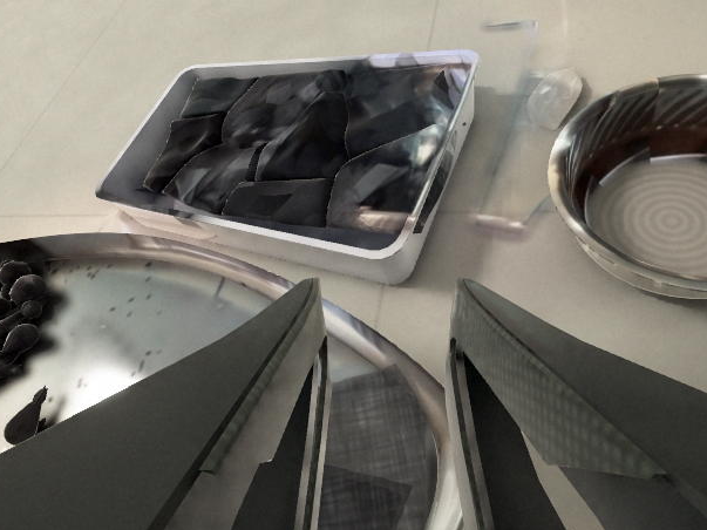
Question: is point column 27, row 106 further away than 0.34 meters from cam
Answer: Yes

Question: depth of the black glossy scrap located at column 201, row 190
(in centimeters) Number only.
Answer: 42.3

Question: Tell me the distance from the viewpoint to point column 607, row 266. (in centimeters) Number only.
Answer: 30.0

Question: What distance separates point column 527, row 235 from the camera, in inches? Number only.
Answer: 14.1

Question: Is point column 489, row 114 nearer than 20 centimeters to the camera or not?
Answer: No

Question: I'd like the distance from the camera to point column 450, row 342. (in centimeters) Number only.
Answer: 8.3

